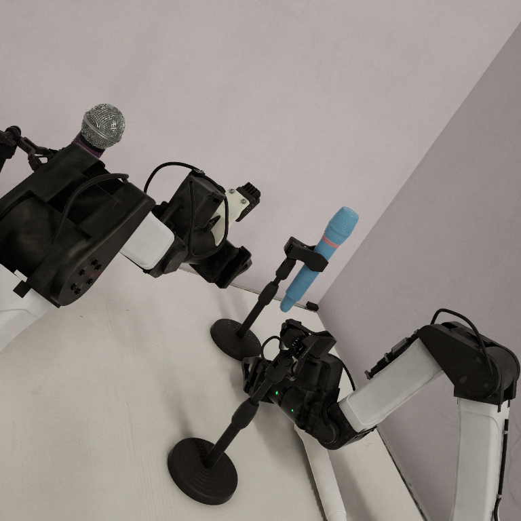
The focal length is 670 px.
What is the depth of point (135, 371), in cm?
108.8
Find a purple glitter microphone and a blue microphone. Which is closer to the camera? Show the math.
Purple glitter microphone: pixel (93, 136), depth ≈ 80.6 cm
Blue microphone: pixel (344, 225), depth ≈ 118.8 cm
Depths: 80.6 < 118.8
Closer to the camera: purple glitter microphone
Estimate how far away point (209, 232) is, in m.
0.96
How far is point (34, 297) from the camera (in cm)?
55.2
